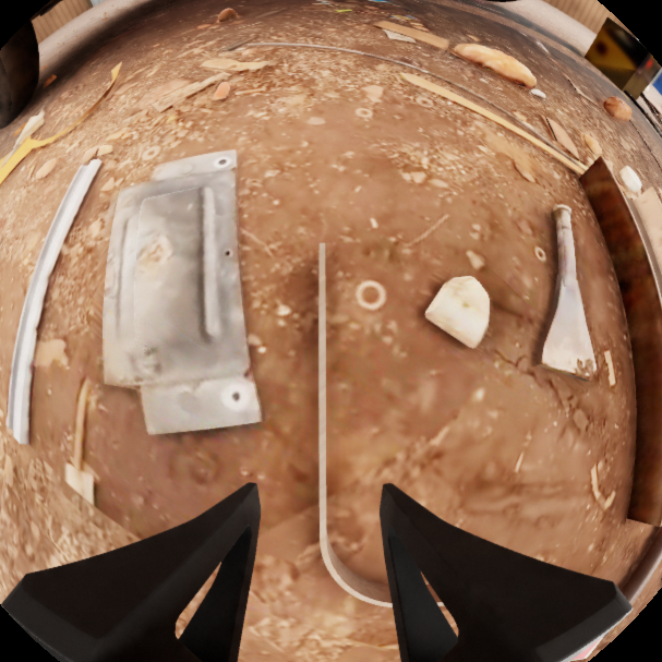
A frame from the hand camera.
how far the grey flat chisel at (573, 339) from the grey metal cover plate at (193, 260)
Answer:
Just about 23.5 cm.
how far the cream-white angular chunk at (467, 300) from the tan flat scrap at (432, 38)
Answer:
Just about 41.2 cm.
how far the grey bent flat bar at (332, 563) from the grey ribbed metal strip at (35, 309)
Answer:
Just about 25.8 cm.
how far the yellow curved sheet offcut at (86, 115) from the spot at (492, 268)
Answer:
Just about 47.1 cm.
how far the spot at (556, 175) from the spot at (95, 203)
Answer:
Just about 41.1 cm.
